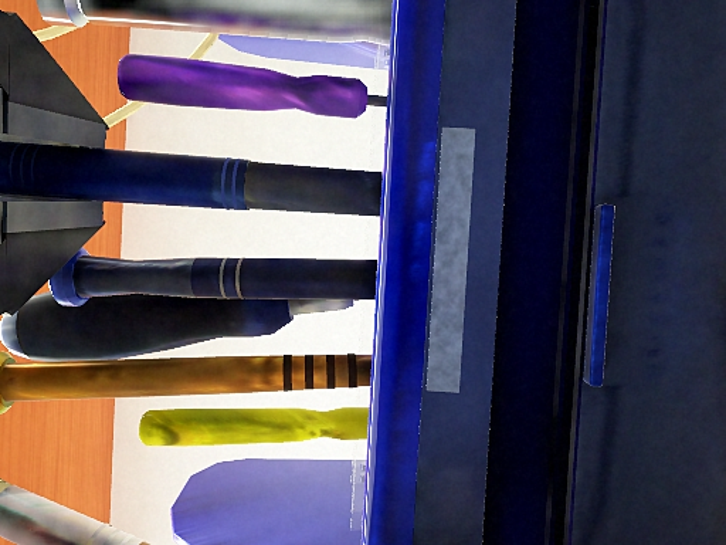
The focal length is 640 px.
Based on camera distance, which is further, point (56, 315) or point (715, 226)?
point (56, 315)

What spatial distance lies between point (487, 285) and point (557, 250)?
0.020 meters

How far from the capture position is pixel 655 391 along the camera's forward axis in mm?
131

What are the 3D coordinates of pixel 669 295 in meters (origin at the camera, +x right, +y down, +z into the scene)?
(0.063, 0.005, 0.130)

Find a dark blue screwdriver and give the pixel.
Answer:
(190, 277)

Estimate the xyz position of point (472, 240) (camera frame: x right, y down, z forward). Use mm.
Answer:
(23, -7, 135)

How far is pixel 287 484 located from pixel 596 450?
174 mm

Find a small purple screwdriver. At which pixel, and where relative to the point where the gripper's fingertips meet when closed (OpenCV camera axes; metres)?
[343,98], offset (0.073, -0.014, -0.015)

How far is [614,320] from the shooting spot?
13.1 cm

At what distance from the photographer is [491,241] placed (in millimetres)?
135

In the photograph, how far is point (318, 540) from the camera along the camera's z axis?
224mm

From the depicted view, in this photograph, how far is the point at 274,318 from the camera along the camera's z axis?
17.5 cm

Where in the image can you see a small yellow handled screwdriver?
[241, 426]

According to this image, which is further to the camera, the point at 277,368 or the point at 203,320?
the point at 203,320

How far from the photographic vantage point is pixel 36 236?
0.132 m

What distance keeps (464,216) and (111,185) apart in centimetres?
8.1

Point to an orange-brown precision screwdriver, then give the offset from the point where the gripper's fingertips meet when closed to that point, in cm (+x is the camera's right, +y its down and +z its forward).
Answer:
[169, 379], offset (3.3, 4.9, -1.3)

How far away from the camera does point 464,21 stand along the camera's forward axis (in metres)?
0.134

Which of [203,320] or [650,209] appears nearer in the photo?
[650,209]

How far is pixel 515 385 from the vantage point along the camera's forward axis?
5.59 inches

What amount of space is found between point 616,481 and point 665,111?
7.7 centimetres
